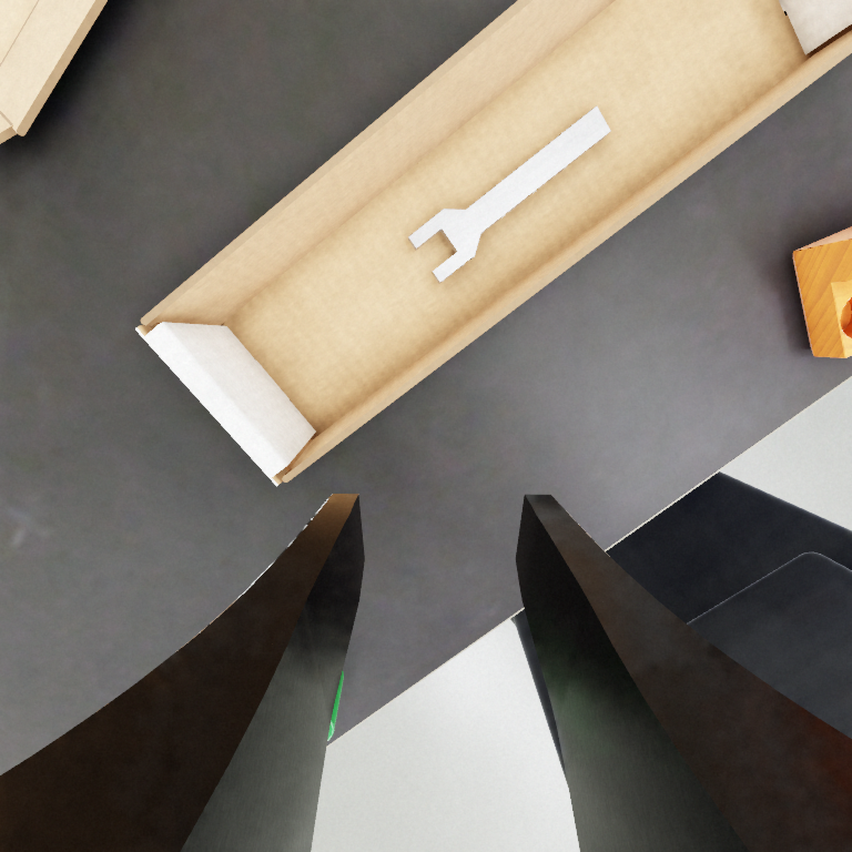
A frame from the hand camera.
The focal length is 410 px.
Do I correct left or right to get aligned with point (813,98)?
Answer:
right
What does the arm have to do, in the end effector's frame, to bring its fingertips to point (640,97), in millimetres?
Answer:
82 mm to the right / 104 mm up / 133 mm forward
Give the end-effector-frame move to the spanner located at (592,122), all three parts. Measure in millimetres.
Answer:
62 mm to the right / 95 mm up / 124 mm forward
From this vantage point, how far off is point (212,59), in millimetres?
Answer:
159 mm
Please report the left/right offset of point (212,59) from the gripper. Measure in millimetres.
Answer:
85 mm to the left
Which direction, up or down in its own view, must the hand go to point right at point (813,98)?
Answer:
up
